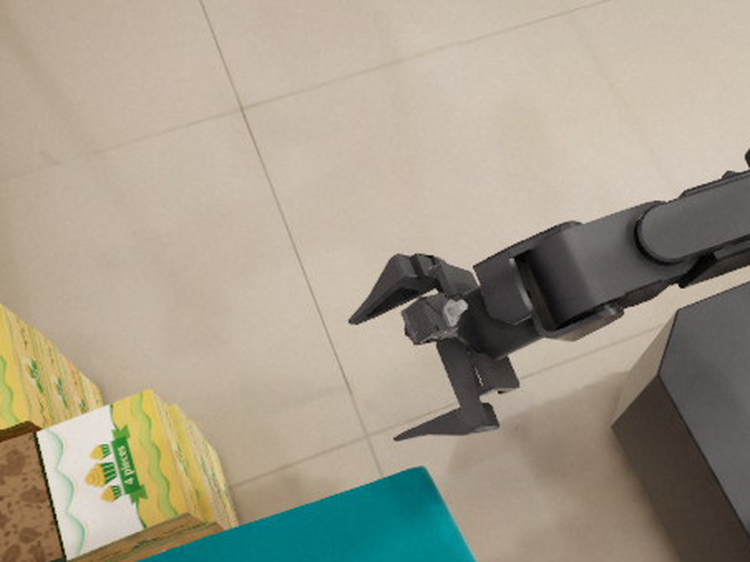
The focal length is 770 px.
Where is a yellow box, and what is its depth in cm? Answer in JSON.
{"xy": [103, 451], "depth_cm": 77.1}
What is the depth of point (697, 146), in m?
1.263
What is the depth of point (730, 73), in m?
1.320
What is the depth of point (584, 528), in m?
1.031
